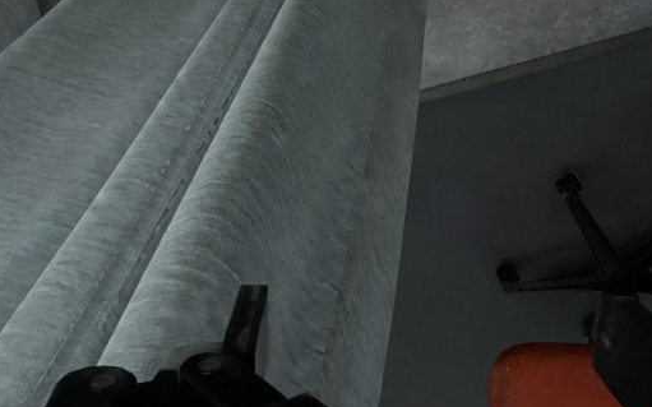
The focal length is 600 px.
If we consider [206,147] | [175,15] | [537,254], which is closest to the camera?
[206,147]

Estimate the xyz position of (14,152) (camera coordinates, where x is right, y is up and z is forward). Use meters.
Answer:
(-0.296, 0.048, 0.565)

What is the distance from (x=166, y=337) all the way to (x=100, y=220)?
141 mm

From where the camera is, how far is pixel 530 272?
1781 mm

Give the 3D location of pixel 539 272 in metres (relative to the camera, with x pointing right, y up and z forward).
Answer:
(0.617, -0.204, 1.777)

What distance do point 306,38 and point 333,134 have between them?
80mm

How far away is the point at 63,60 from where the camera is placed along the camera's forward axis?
72.1cm

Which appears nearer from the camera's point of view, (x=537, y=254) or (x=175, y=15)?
(x=175, y=15)

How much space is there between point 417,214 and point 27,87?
1.211 meters

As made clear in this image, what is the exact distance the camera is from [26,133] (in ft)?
1.943

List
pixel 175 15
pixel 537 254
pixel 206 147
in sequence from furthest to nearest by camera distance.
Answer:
pixel 537 254, pixel 175 15, pixel 206 147

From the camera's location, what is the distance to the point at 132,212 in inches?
14.26

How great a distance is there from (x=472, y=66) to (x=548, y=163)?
0.334m

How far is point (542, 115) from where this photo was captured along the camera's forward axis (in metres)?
1.478

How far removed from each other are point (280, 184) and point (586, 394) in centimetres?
109.7

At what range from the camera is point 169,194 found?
387 millimetres

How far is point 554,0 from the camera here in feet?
4.323

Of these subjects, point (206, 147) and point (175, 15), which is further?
point (175, 15)

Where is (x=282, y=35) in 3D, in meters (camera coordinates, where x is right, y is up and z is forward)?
(-0.035, 0.129, 0.475)

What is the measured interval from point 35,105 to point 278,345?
0.442m

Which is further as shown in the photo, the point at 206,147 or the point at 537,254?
the point at 537,254

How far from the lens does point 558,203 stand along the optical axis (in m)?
1.623

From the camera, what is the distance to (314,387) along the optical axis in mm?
360
